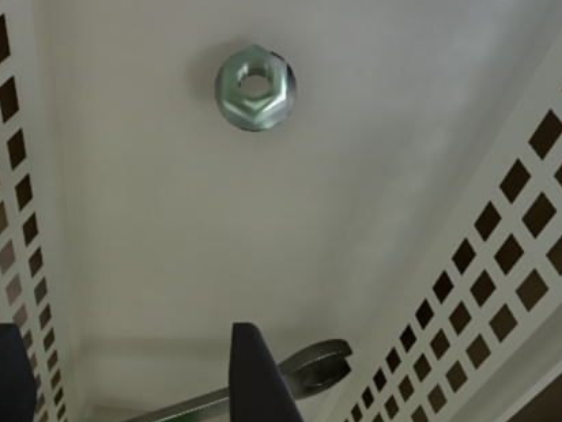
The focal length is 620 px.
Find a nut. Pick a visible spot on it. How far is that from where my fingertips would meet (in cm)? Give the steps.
Where the fingertips would meet: pixel (131, 355), depth ≈ 8.9 cm
Nut: pixel (226, 86), depth ≈ 12.2 cm
Forward = object depth - fingertip depth = 12.2 - 8.9 = 3.3 cm
Right of the fingertips ≈ 1.2 cm
Down from the fingertips ≈ -4.9 cm
Straight-line distance = sqrt(forward^2 + right^2 + down^2) = sqrt(3.3^2 + 1.2^2 + (-4.9)^2) = 6.0 cm
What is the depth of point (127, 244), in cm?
17.7
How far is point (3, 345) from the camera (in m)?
0.079
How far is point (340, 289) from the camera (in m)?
0.189
